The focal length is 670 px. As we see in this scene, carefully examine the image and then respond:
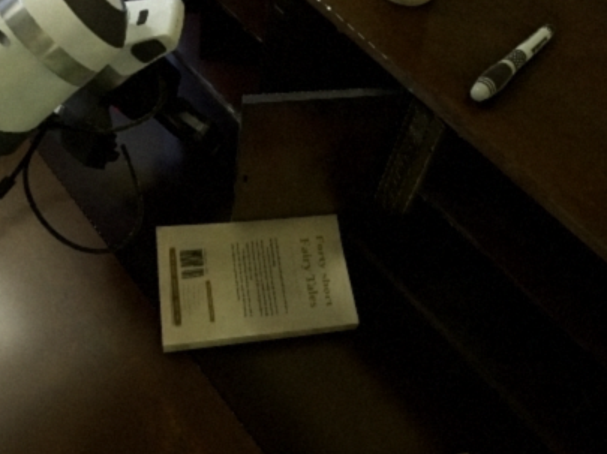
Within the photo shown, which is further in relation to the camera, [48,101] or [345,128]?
[345,128]

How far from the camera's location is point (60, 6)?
1.612ft

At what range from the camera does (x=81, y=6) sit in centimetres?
49.7

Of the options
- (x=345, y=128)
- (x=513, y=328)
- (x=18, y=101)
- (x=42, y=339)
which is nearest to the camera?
(x=18, y=101)

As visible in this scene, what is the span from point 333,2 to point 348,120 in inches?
4.45

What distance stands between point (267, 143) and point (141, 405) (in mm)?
279

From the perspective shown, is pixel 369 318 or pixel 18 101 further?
pixel 369 318

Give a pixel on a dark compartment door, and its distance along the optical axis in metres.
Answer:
(309,179), 0.694 metres

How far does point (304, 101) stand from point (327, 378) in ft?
0.933

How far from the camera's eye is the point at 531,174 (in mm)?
537

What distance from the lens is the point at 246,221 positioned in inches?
29.20

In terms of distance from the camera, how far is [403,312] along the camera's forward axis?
2.444ft

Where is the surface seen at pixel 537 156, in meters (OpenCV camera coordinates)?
(0.191, -0.058, 0.548)

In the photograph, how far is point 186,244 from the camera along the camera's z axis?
2.358 ft

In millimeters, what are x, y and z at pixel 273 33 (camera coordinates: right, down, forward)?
(-33, -212, 717)

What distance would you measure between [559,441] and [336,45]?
480 mm

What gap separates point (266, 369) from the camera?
69.3cm

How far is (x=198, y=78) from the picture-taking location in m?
0.877
